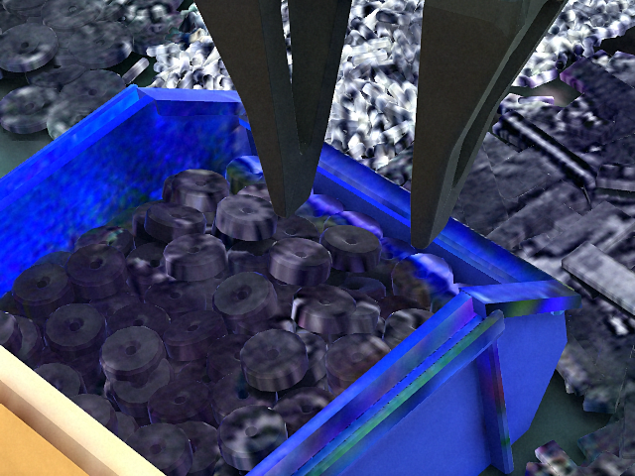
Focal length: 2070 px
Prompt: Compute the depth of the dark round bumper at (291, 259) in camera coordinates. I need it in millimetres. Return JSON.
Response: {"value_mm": 484}

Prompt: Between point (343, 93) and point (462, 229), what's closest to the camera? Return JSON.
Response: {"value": "point (462, 229)"}

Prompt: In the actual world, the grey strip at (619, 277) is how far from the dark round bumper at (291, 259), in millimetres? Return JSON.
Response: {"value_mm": 90}

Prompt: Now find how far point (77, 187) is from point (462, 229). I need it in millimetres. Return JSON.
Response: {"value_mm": 96}

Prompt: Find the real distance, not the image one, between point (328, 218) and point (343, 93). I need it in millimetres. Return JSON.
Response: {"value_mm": 70}

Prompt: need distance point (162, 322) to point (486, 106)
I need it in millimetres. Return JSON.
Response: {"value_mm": 92}

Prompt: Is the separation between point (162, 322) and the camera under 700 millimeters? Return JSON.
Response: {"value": true}

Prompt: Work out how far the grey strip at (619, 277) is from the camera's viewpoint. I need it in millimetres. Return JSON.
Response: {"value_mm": 520}

